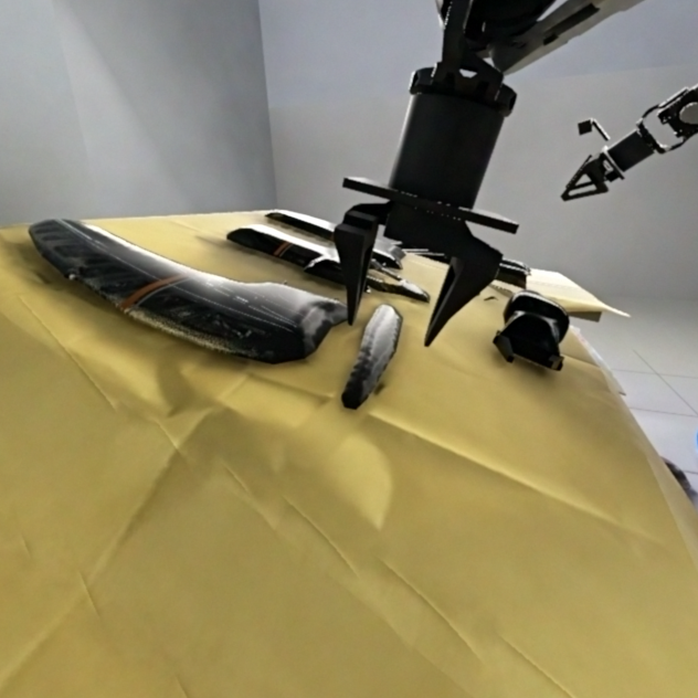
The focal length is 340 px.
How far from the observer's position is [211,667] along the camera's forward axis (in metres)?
0.14

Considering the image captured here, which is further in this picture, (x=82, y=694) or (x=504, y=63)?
(x=504, y=63)

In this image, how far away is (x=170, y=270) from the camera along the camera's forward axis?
268 millimetres

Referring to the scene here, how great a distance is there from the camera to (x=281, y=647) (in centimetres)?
13.8

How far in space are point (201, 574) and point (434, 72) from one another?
23.9 cm

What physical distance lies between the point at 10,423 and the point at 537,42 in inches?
12.45

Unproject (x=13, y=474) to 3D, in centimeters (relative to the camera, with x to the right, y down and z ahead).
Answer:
(-14.2, 4.5, 16.9)

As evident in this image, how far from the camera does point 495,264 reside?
0.19 m

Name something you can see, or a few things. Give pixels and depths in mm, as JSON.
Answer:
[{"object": "small black fin", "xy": [355, 392], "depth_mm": 216}, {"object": "black model shell", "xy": [533, 338], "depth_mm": 302}]

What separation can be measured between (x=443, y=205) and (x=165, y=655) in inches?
8.51

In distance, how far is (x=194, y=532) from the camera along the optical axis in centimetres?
15.3

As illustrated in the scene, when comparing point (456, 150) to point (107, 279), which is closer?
point (456, 150)

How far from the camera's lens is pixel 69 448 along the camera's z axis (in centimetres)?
17.1

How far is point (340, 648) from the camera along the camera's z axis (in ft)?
0.45

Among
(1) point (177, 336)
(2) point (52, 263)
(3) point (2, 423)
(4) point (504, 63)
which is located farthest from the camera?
(2) point (52, 263)

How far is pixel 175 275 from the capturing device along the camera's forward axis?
0.26m

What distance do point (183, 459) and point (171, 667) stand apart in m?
0.06

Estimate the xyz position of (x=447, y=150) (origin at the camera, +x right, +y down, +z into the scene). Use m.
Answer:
(0.056, -0.114, 0.166)
